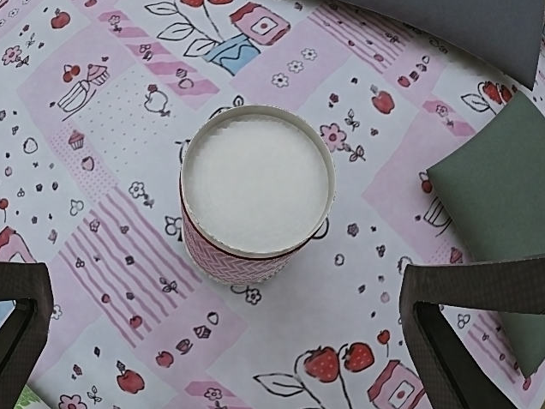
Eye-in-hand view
What would you say the width of the red ripple paper cup located at (278, 189) is? In m, please. Tell me briefly.

Edge to edge, the red ripple paper cup located at (278, 189) spans 0.059 m.

